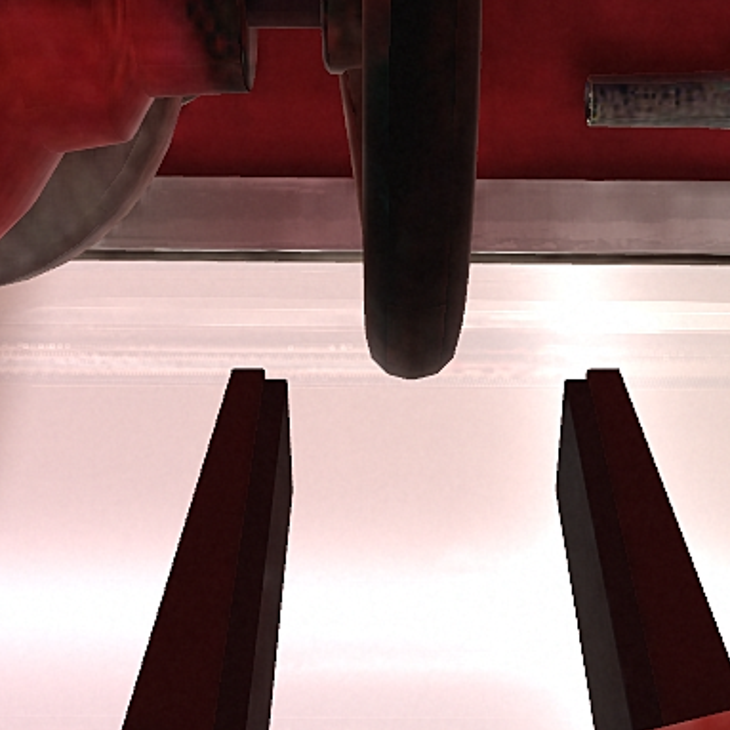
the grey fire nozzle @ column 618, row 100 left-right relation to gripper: right
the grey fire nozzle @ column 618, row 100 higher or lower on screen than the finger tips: higher
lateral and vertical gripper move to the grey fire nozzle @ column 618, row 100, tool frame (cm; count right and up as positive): (9.5, -12.4)
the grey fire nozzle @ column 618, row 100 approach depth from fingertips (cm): 38.5
